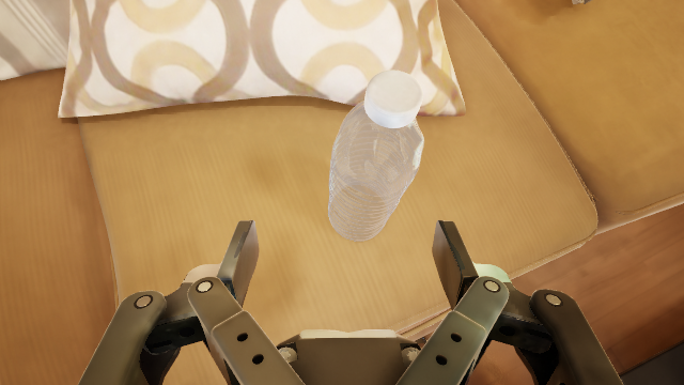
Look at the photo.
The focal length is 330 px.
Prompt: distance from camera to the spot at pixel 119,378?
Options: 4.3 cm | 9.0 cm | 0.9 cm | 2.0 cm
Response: 9.0 cm

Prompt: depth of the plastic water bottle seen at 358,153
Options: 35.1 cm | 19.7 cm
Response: 19.7 cm

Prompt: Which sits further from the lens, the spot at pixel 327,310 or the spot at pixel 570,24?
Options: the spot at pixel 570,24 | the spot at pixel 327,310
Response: the spot at pixel 570,24

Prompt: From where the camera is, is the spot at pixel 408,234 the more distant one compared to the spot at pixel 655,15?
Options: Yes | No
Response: No

